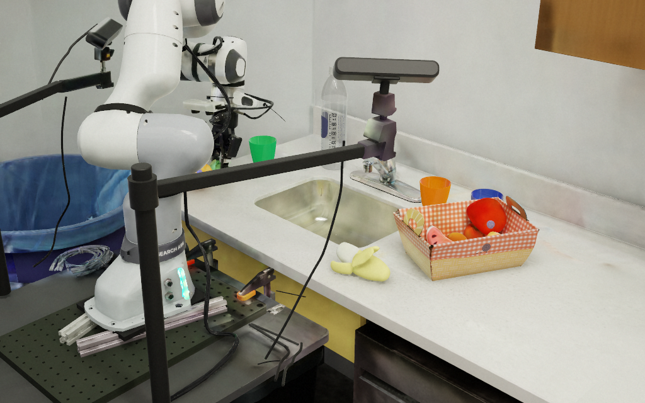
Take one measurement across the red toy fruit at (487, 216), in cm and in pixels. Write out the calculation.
Real size ~ 7.4 cm
Edge pixels: (473, 224), (503, 209)
Apparent size = sqrt((503 - 473)**2 + (224 - 209)**2) = 34 px
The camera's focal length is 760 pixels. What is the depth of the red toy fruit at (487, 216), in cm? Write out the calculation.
Depth = focal length * real size / apparent size = 760 * 7.4 / 34 = 165.4 cm
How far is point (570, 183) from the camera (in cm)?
183.5
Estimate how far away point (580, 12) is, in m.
1.30
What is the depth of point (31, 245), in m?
1.84
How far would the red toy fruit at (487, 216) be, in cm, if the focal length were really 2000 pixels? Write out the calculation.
Depth = focal length * real size / apparent size = 2000 * 7.4 / 34 = 435.3 cm
